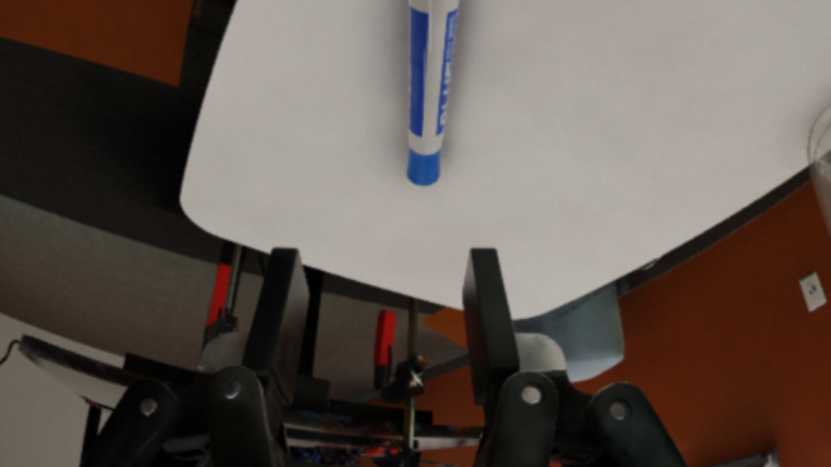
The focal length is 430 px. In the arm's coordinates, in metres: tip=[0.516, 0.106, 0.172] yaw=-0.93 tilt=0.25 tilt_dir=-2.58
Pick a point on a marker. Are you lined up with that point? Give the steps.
Marker: pixel (434, 60)
Spot straight below the gripper: (394, 59)
Offset right in the image ≈ 0.015 m
Offset up in the image ≈ 0.012 m
Image right, in the arm's axes = (cos(yaw), sin(yaw)) = (cos(-0.93), sin(-0.93)) = (0.598, -0.802)
Image up, in the arm's axes = (-sin(yaw), cos(yaw)) = (0.802, 0.598)
Move = offset right × image right + offset up × image up = 0.015 × (0.598, -0.802) + 0.012 × (0.802, 0.598) = (0.019, -0.005) m
Goal = tip + move = (0.516, 0.106) + (0.019, -0.005) = (0.535, 0.101) m
Length of the move = √(0.019² + (-0.005)²) = 0.01965 m
Lined up (within 0.02 m)? 0.01965 < 0.02, so yes
